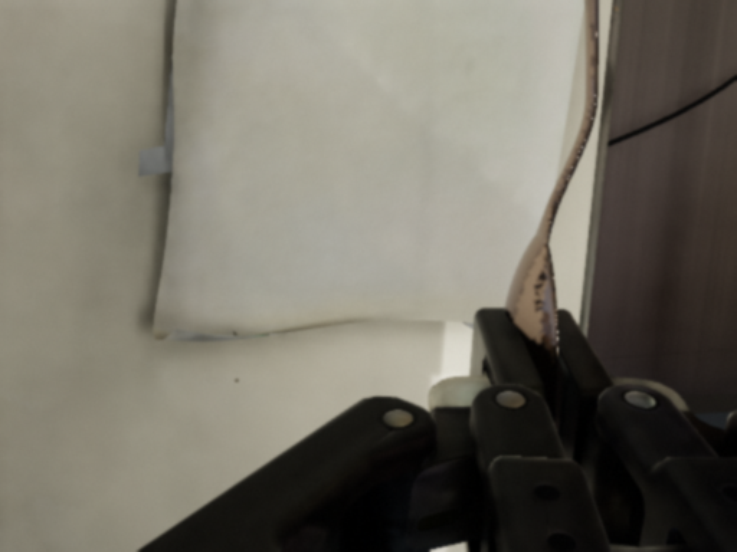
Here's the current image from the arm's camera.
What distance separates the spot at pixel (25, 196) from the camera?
Around 8.9 inches
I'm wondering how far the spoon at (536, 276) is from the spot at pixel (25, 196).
Around 5.9 inches
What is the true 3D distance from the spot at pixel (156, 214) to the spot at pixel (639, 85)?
Around 50.0 inches
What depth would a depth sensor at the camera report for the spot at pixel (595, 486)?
Around 5.1 inches
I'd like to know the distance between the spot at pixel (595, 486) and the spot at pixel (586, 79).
Around 3.3 inches
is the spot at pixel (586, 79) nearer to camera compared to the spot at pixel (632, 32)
Yes
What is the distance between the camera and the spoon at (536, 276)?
Around 6.1 inches
